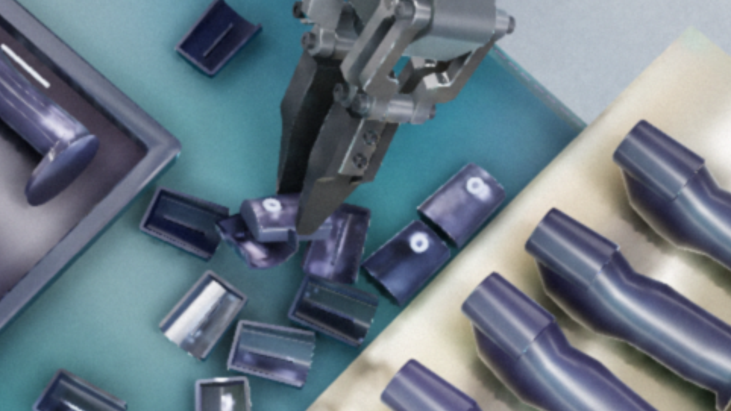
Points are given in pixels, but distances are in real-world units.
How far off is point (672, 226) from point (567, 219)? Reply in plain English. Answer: Estimated: 39 mm.
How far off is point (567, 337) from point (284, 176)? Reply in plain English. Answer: Estimated: 118 mm.
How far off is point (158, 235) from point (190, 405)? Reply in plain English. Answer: Estimated: 64 mm.
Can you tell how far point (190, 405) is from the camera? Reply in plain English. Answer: 947 mm, roughly.
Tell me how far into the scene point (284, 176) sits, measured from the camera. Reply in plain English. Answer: Roughly 939 mm from the viewpoint.
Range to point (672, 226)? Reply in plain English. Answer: The camera is 928 mm from point (672, 226).
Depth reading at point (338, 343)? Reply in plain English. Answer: It's about 952 mm away.
